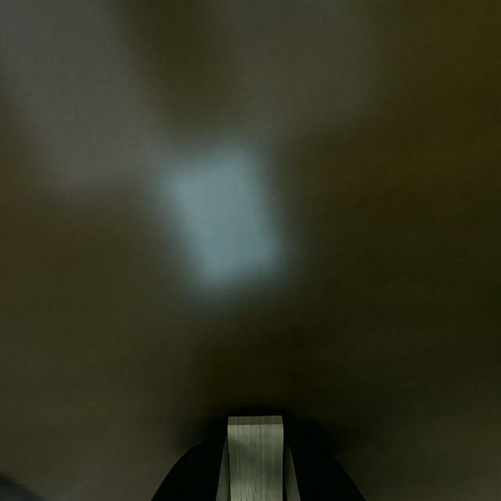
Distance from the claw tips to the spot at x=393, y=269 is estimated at 0.08 meters.
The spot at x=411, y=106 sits 0.12 meters from the gripper's fingertips.
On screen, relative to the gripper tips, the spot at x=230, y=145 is higher.
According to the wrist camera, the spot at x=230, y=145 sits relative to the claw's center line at 0.10 meters up.
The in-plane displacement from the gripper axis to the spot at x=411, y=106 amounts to 0.04 meters right and 0.11 meters up.
